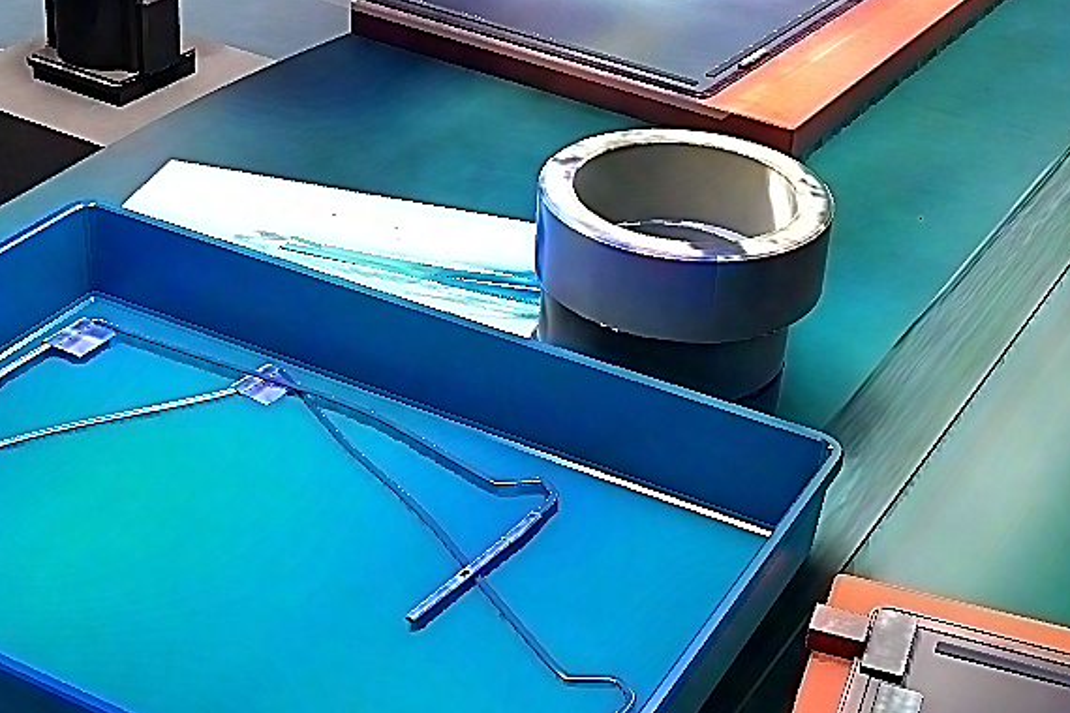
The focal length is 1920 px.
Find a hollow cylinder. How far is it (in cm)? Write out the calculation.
Position in the image: (584, 271)
Opposite edges: (537, 221), (827, 250)
Size in the image = sqrt((827 - 537)^2 + (250 - 221)^2) = 291 px
Physical size: about 10.7 cm
Depth = focal length * physical size / size in the image = 1920 * 10.7 / 291 = 70.6 cm
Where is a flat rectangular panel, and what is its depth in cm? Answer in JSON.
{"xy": [657, 0], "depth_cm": 109.3}
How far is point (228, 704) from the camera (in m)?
0.586
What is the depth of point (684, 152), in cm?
76.3
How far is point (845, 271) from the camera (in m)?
0.861
